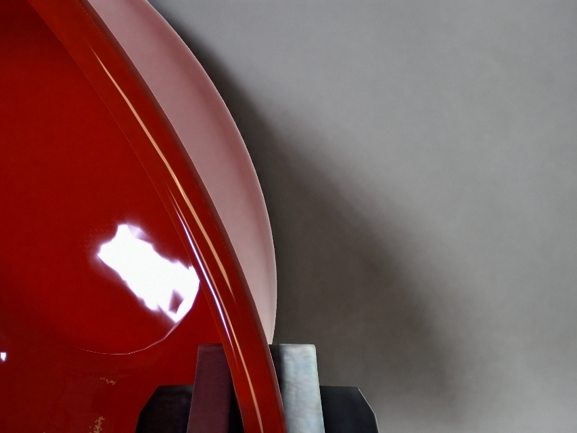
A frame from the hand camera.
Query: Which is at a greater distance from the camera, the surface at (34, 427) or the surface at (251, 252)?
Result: surface at (34, 427)
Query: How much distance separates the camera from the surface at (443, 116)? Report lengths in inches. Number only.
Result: 5
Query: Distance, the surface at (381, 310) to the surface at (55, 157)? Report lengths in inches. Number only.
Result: 3
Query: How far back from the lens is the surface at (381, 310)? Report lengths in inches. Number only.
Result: 6
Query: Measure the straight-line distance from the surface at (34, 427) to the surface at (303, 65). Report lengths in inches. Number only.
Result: 4
